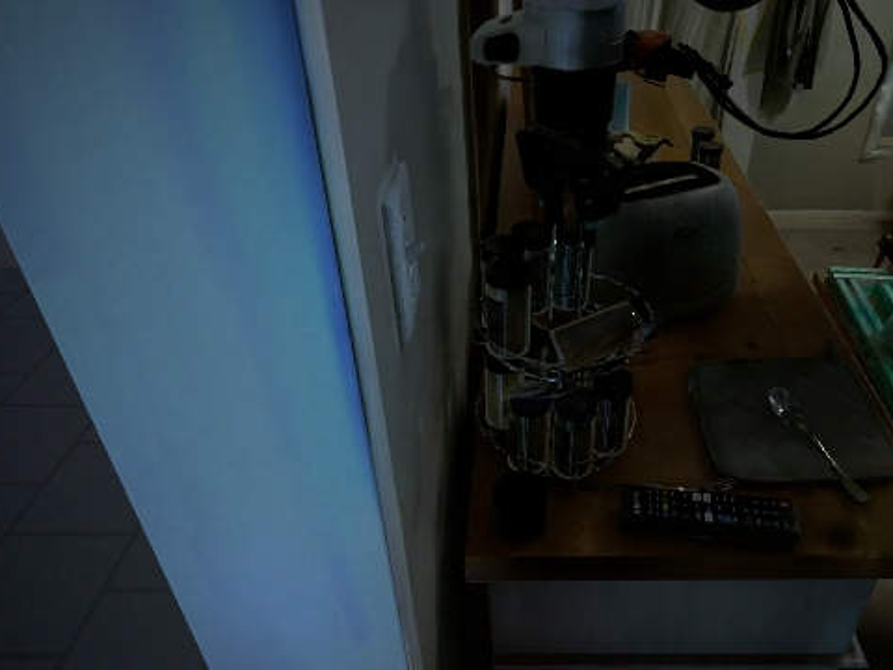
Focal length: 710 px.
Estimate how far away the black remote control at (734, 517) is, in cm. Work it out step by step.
Actual size: about 17.2 cm
Endpoints: (619, 508), (799, 523)
Size in pixels = sqrt((799 - 619)^2 + (523 - 508)^2) = 181 px
Depth = focal length * actual size / size in pixels = 710 * 17.2 / 181 = 67.5 cm
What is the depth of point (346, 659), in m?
0.502
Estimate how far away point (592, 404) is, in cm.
69.1
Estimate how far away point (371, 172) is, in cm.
40.3
